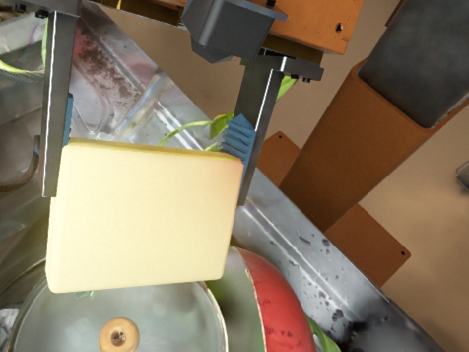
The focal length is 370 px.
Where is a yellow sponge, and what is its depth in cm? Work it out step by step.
Location: (171, 223)
Endpoints: (50, 213), (231, 231)
Apparent size = √((231 - 50)² + (231 - 213)²) = 182 px
Physical size ≈ 9.1 cm
Depth = focal length · physical size / apparent size = 370 · 9.1 / 182 = 18.5 cm
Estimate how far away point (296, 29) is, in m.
0.162
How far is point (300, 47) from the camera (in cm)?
17.1
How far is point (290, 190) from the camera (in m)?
0.787
